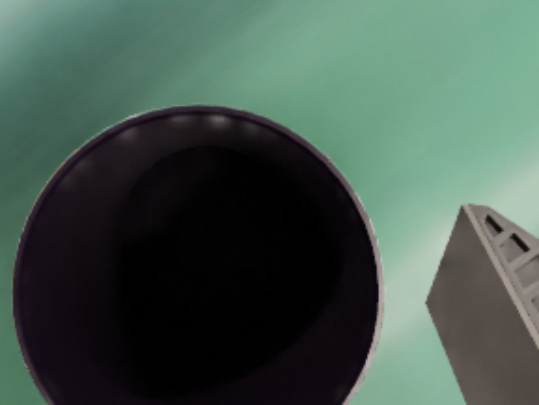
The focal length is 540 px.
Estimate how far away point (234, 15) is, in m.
0.191
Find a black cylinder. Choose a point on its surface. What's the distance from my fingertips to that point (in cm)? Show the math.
Where the fingertips would meet: pixel (189, 188), depth ≈ 11.7 cm
Black cylinder: pixel (224, 265), depth ≈ 17.5 cm
Forward = object depth - fingertip depth = 17.5 - 11.7 = 5.8 cm
Right of the fingertips ≈ 0.9 cm
Down from the fingertips ≈ 2.9 cm
Straight-line distance = sqrt(forward^2 + right^2 + down^2) = sqrt(5.8^2 + 0.9^2 + 2.9^2) = 6.5 cm
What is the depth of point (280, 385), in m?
0.110
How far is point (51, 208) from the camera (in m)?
0.093
